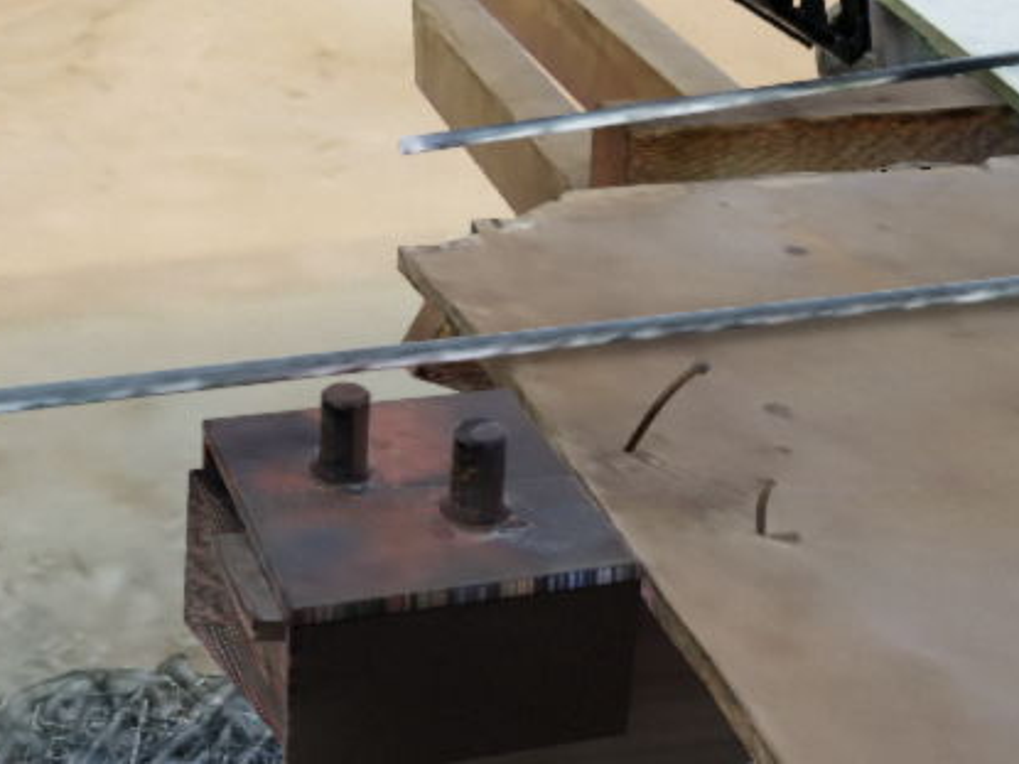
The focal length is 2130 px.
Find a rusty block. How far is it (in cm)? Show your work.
Location: (492, 556)
Endpoints: (275, 593), (620, 535)
Apparent span = √((620 - 275)² + (593 - 535)²) = 350 px
Real span ≈ 9.0 cm
Depth = focal length × real span / apparent span = 2130 × 9.0 / 350 = 54.8 cm
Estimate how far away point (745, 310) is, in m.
0.665
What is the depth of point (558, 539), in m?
0.533
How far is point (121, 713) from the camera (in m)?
1.900
